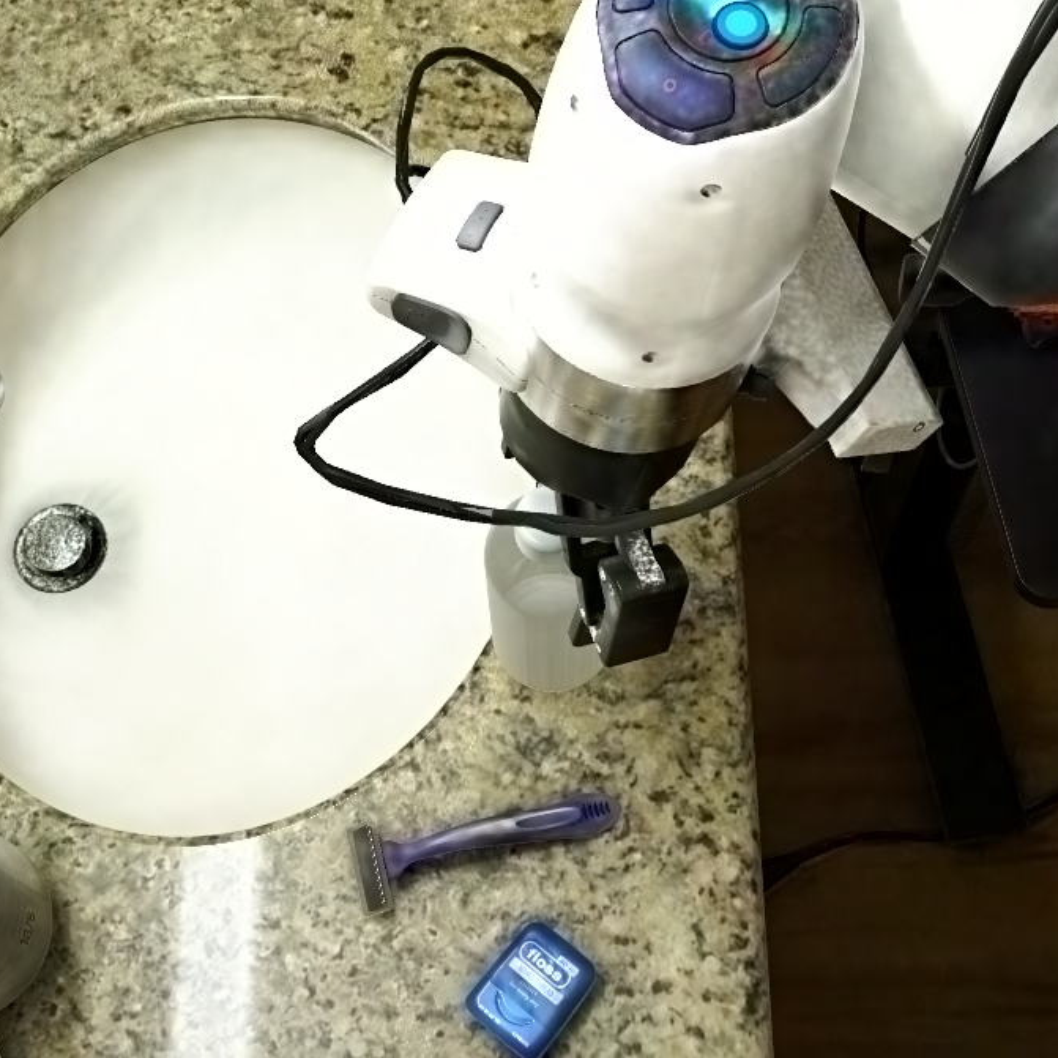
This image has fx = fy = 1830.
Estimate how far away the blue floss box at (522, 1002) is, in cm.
80.6
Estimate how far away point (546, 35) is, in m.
1.053
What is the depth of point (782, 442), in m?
1.864
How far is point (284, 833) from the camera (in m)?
0.869
